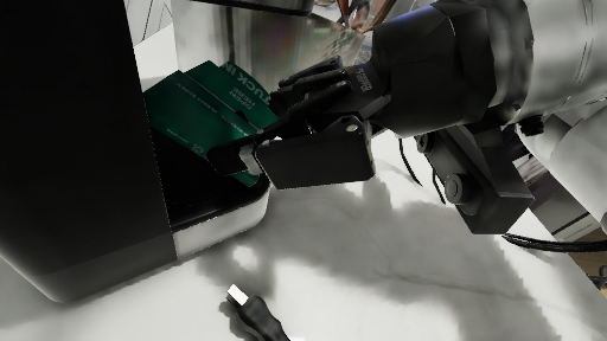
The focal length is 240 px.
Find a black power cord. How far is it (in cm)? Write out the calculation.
Pixel: (263, 326)
Opposite edges: (241, 327), (267, 308)
Apparent size = √((267 − 241)² + (327 − 308)²) = 32 px
True size ≈ 2.0 cm
Distance from the camera = focal length × true size ÷ apparent size = 240 × 2.0 ÷ 32 = 15.0 cm
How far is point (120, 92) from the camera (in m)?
0.087
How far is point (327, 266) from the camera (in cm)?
21.2
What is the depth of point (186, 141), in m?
0.160
